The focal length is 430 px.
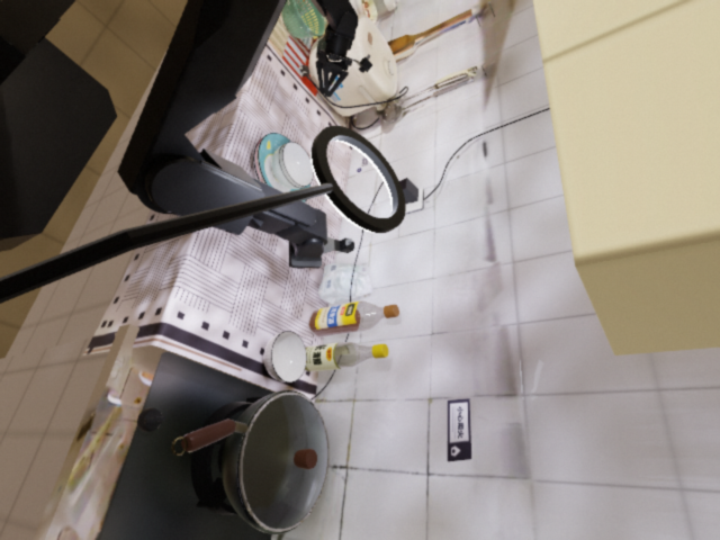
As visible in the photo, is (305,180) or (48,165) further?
(48,165)

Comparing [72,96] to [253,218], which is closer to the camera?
[253,218]

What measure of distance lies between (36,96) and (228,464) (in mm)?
1174

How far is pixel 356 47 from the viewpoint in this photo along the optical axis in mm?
1284

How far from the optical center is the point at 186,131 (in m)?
0.555

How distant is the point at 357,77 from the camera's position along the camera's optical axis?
52.53 inches

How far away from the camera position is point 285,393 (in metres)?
0.897

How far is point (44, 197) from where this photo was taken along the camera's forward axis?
1.194 metres

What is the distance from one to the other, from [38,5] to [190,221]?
847mm

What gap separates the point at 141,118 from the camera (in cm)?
56.8

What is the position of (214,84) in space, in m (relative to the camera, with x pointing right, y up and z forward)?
(-0.183, 0.233, 0.543)

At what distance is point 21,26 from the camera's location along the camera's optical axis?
0.844m

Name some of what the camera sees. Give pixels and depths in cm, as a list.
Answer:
- white salt bag (342, 276): 119.1 cm
- yellow capped vinegar bottle (315, 356): 105.9 cm
- white ribbed bowl (280, 358): 103.0 cm
- brown capped cooking wine (340, 321): 108.6 cm
- glass wok lid (290, 491): 83.3 cm

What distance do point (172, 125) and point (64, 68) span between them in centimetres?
110.3

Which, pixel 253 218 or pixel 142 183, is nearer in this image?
pixel 142 183

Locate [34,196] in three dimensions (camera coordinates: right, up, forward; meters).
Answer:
(-0.885, 0.200, 1.174)

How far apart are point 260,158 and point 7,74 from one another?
0.561 m

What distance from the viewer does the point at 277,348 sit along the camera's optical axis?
1026 mm
